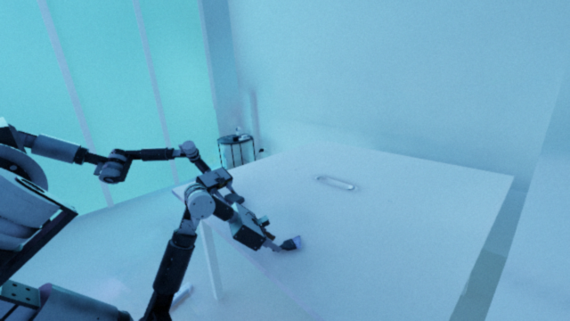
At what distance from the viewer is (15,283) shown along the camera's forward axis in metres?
0.381

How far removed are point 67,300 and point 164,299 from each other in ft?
0.722

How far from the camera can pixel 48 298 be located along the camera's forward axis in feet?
1.238

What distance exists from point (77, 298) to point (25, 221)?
17.1cm

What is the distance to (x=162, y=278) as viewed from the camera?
1.805ft

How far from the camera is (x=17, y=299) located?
352 mm

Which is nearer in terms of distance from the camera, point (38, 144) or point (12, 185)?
point (12, 185)

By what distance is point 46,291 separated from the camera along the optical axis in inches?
15.49

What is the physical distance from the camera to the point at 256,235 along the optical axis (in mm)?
637

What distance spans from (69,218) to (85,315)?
17.2 cm

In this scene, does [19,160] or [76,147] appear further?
[76,147]

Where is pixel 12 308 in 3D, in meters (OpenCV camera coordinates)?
(-0.406, 0.219, 0.357)

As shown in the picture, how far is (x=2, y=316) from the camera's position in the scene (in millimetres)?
341

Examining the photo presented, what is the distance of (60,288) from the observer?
40.5 centimetres

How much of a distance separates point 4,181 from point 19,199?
2.9cm

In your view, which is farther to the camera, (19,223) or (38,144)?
(38,144)

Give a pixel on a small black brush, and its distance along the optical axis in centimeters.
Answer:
(297, 241), 78.1 centimeters

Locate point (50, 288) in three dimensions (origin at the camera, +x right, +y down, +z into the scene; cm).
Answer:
(-38.5, 21.0, 39.4)
